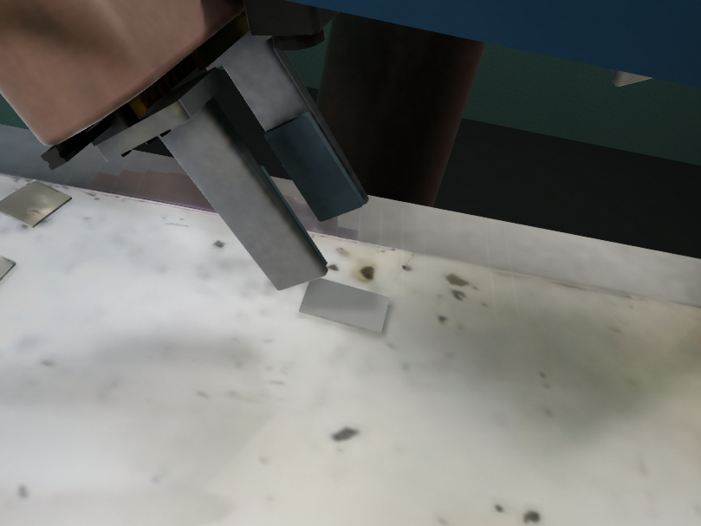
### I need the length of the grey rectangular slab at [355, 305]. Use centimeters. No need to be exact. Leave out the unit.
3

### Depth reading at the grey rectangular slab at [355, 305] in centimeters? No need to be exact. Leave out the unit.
32

